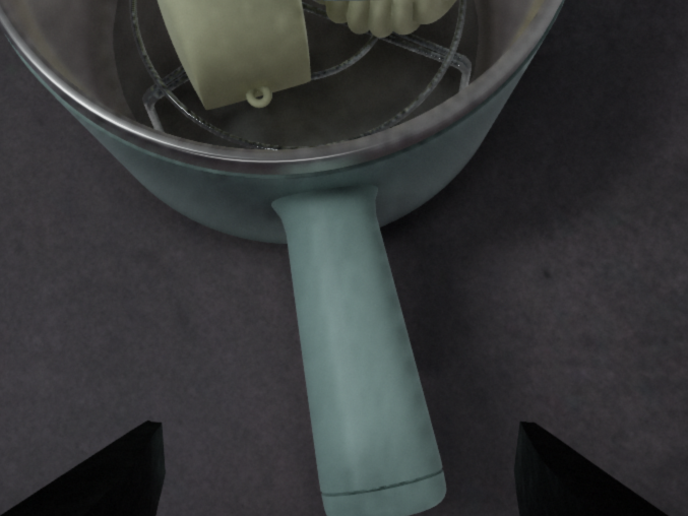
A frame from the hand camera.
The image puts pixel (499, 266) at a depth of 10.1 inches.
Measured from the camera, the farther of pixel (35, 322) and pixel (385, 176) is pixel (35, 322).
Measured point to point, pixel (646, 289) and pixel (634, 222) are 0.9 inches apart.
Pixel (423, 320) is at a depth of 9.9 inches.
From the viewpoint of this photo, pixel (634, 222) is 10.2 inches away.
